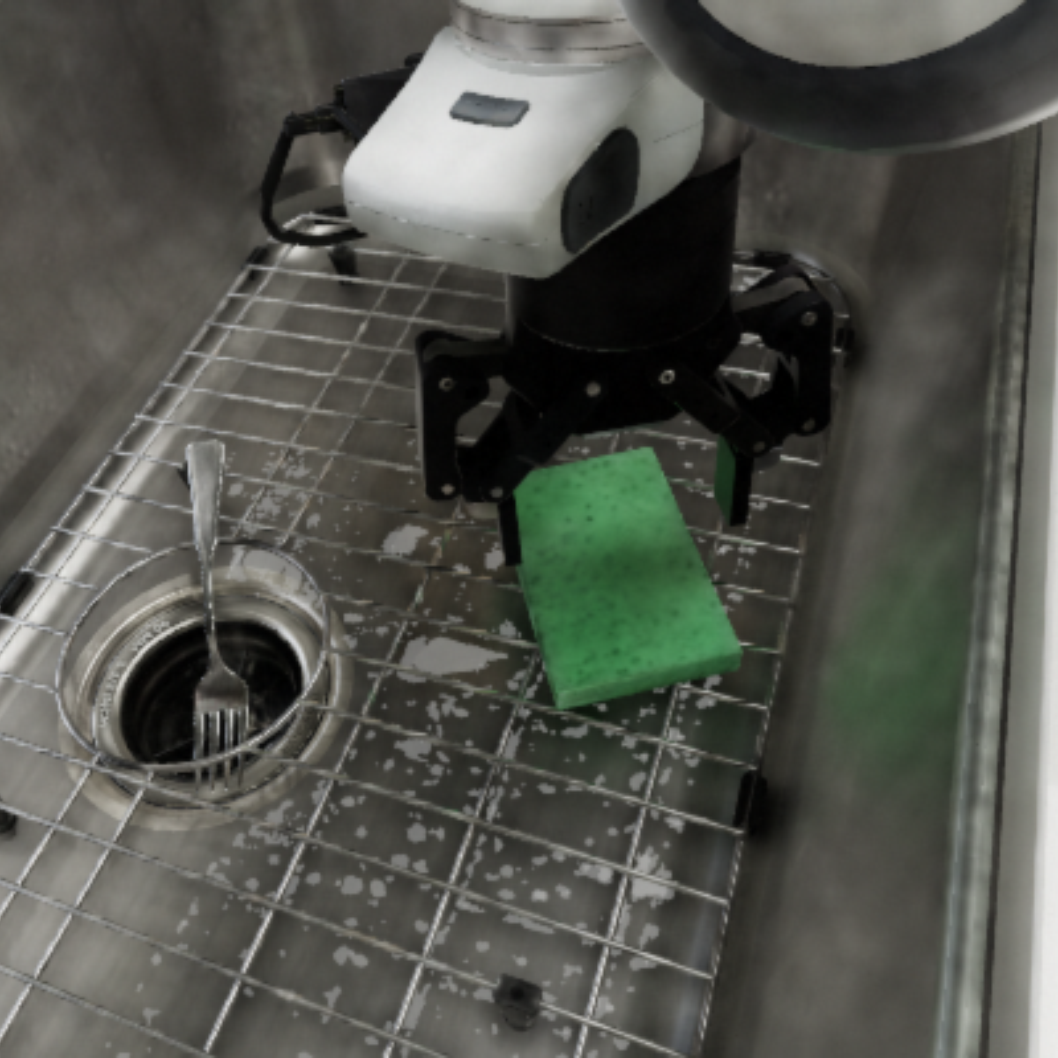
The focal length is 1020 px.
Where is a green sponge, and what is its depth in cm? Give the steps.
Position in the image: (583, 519)
Edge pixels: (526, 601), (698, 552)
Apparent size = sqrt((698 - 526)^2 + (601 - 552)^2) = 179 px
Real size ≈ 7.7 cm
Distance = focal length * real size / apparent size = 1020 * 7.7 / 179 = 43.9 cm
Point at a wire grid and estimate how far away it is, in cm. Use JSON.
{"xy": [519, 1014], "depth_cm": 34.8}
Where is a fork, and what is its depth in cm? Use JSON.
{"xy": [215, 686], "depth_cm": 47.7}
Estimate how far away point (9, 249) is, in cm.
47.4
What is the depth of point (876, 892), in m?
0.211
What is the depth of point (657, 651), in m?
0.409
